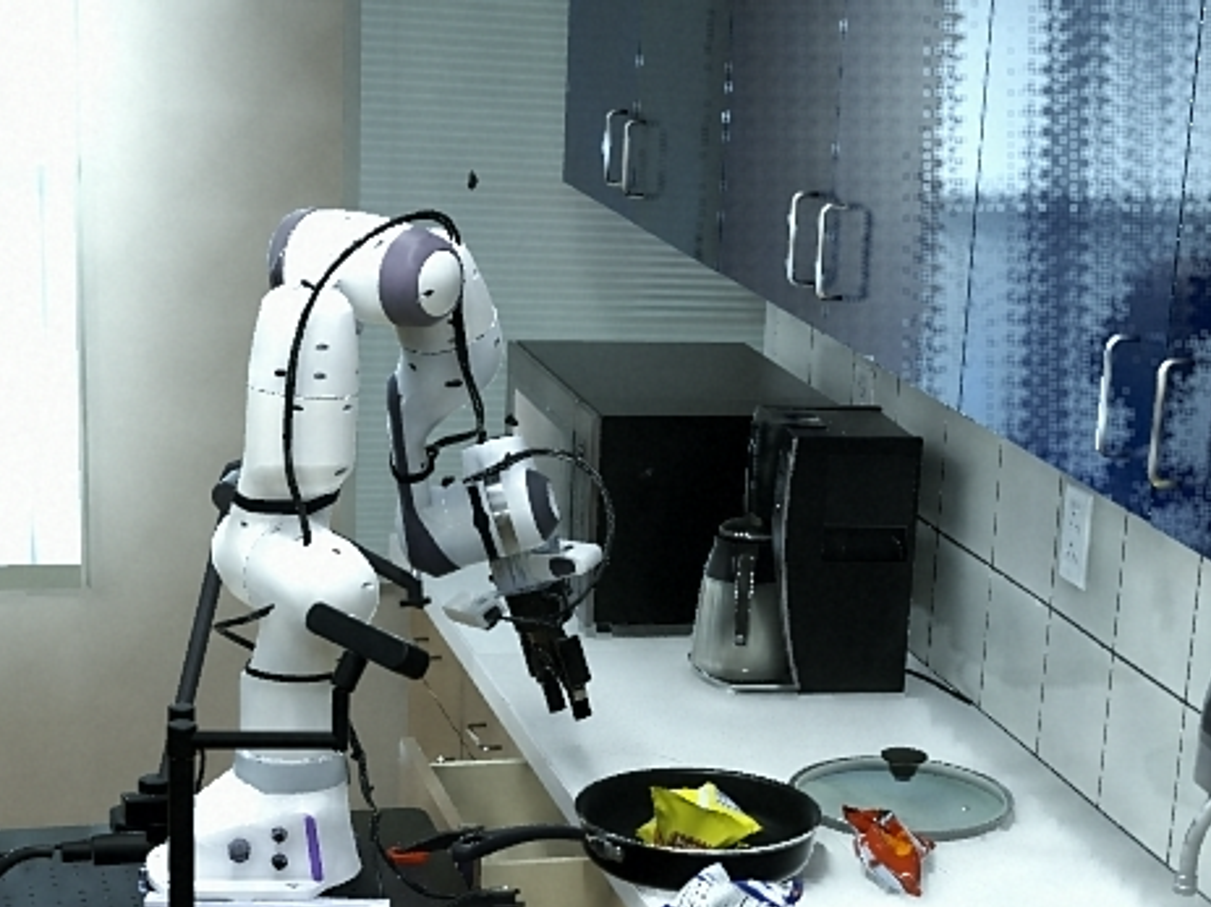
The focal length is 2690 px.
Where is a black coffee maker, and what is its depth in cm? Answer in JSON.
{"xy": [846, 495], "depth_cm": 359.6}
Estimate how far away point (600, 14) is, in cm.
396.3
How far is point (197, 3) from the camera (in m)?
4.141
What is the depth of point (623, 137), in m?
3.867
